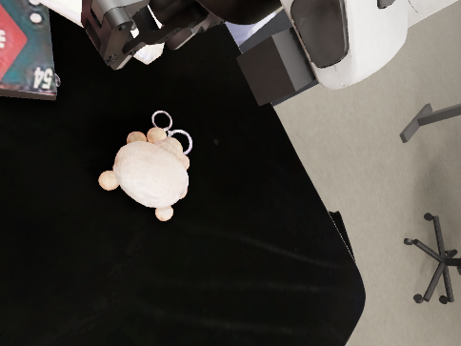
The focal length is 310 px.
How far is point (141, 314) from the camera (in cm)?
29.8
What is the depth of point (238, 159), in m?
0.40
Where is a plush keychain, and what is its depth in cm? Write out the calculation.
Location: (149, 165)
Edge pixels: (126, 145), (188, 184)
Span in pixels = √((188 − 126)² + (184 − 145)²) = 73 px
Physical span ≈ 6.5 cm
Depth = focal length × physical span / span in pixels = 310 × 6.5 / 73 = 27.6 cm
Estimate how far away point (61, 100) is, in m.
0.28
